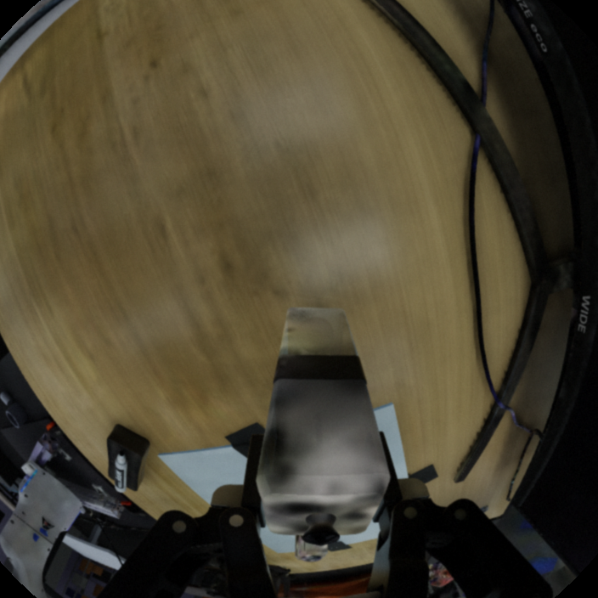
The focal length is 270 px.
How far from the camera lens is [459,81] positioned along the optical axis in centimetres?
13.7

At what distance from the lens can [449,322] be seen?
220 mm

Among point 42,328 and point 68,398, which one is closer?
point 42,328

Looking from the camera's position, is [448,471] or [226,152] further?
[448,471]

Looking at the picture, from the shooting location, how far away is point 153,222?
189 mm

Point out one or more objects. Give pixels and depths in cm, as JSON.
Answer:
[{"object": "marker", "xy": [121, 458], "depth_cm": 23.7}]

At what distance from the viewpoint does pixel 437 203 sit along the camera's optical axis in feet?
0.607

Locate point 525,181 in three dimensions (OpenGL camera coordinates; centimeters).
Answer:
(21.0, 10.9, -17.3)

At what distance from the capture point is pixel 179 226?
0.191 metres

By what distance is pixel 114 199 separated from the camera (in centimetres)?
18.1

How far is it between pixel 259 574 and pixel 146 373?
24.0 cm

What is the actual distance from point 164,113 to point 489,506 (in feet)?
2.826

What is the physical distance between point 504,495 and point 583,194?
643mm

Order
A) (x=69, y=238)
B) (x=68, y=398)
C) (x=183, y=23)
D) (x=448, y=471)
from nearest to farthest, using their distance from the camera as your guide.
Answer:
(x=183, y=23) < (x=69, y=238) < (x=68, y=398) < (x=448, y=471)

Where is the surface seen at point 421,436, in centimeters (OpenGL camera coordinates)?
(14.5, -16.2, -27.0)

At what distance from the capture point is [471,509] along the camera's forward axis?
61 millimetres

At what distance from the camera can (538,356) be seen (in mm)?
238

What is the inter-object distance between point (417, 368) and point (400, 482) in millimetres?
169
